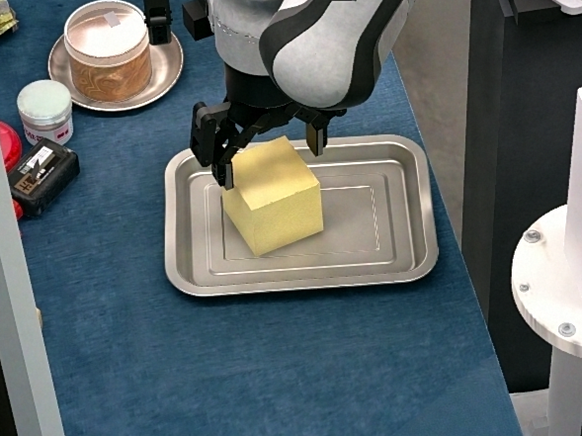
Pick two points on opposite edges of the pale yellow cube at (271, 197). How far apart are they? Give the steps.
True size: about 9.6 cm
Edge pixels: (252, 148), (290, 243)
Apparent size = sqrt((290 - 252)^2 + (243 - 148)^2) = 102 px
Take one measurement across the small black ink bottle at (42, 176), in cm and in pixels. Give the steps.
True size: about 5.0 cm
Edge pixels: (22, 157), (60, 193)
Apparent size = sqrt((60 - 22)^2 + (193 - 157)^2) = 52 px
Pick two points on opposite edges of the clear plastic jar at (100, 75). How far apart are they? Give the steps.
True size: about 8.1 cm
Edge pixels: (72, 80), (151, 69)
Apparent size = sqrt((151 - 72)^2 + (80 - 69)^2) = 80 px
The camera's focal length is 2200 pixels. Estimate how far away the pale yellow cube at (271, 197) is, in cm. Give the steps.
Depth = focal length * true size / apparent size = 2200 * 9.6 / 102 = 207.1 cm
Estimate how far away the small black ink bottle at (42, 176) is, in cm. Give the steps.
Depth = focal length * true size / apparent size = 2200 * 5.0 / 52 = 211.5 cm
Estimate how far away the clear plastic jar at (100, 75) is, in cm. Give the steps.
Depth = focal length * true size / apparent size = 2200 * 8.1 / 80 = 222.8 cm
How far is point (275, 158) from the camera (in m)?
2.06
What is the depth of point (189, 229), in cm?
209.5
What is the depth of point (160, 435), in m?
1.94
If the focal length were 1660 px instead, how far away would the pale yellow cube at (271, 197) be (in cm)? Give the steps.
Depth = focal length * true size / apparent size = 1660 * 9.6 / 102 = 156.2 cm
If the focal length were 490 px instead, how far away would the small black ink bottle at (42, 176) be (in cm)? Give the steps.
Depth = focal length * true size / apparent size = 490 * 5.0 / 52 = 47.1 cm
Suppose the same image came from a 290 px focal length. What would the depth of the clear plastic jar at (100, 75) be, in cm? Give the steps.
Depth = focal length * true size / apparent size = 290 * 8.1 / 80 = 29.4 cm
